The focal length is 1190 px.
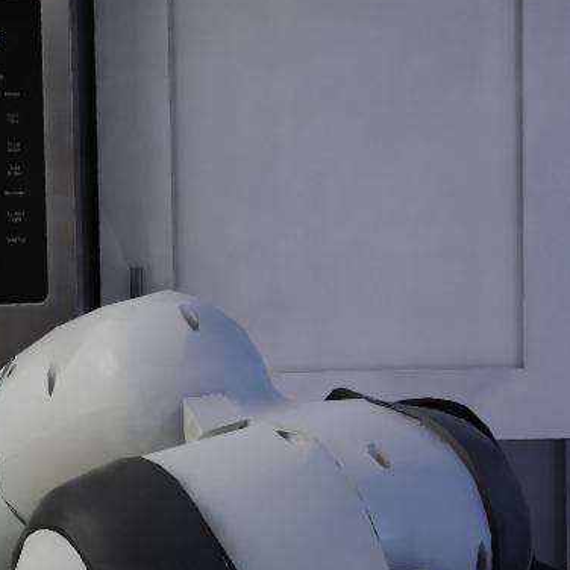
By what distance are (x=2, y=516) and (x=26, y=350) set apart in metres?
0.076

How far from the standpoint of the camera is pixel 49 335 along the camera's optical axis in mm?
551

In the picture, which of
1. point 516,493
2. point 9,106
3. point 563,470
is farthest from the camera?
point 563,470

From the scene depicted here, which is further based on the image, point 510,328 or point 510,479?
point 510,328

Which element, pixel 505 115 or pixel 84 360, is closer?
pixel 84 360

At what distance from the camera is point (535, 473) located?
1.447 meters

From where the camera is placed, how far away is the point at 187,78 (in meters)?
1.078

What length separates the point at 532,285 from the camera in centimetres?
109.4

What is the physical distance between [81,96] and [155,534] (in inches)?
28.40

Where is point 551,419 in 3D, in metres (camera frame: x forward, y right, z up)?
(1.104, 0.246, -0.124)

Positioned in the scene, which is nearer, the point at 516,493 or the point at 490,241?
the point at 516,493

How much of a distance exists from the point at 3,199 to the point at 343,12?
0.346 metres

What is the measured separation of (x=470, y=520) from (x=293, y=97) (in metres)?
0.674

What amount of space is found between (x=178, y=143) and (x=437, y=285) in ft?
0.891

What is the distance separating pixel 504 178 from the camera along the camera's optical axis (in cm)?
109.1

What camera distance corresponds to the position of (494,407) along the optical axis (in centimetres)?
110.2

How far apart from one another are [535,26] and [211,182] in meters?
0.328

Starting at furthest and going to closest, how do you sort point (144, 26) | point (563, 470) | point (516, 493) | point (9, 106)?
1. point (563, 470)
2. point (144, 26)
3. point (9, 106)
4. point (516, 493)

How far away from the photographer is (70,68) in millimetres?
999

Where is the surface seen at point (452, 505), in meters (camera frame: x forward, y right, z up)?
(0.459, 0.064, -0.085)

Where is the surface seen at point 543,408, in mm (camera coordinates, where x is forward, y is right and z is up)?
(1103, 239, -114)

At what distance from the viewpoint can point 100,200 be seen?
3.543 feet

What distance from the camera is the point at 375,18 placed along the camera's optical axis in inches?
42.37
